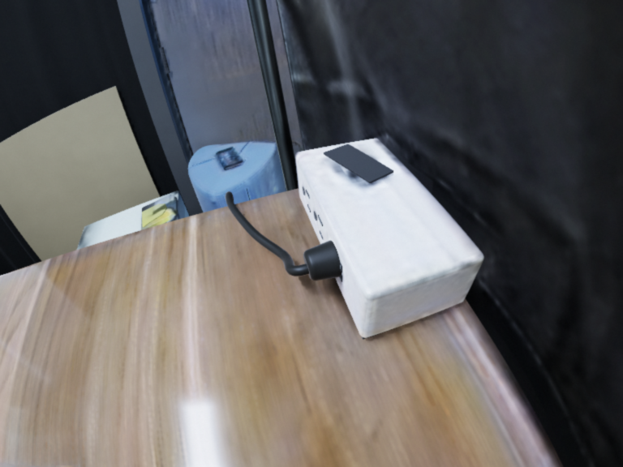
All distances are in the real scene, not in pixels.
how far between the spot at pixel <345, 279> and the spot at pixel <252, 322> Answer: 6.4 cm
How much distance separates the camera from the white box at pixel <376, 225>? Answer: 17.1 cm
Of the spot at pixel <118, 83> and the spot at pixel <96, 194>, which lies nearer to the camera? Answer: the spot at pixel <118, 83>
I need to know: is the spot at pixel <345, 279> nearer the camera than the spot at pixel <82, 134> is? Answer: yes
